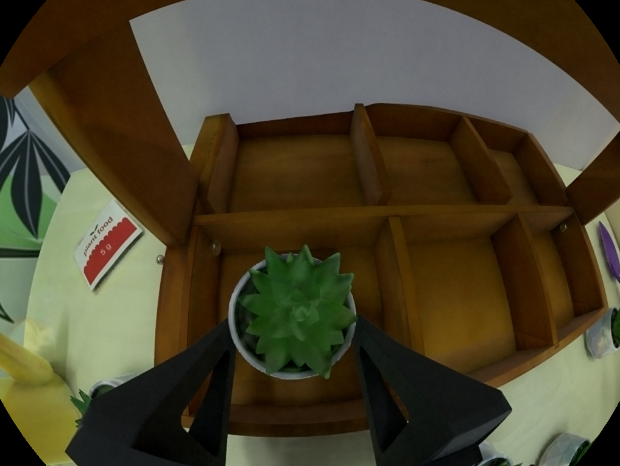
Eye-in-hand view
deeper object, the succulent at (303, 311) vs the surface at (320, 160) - The surface at (320, 160)
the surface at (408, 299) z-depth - 4.9 inches
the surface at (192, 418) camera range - 3.6 inches
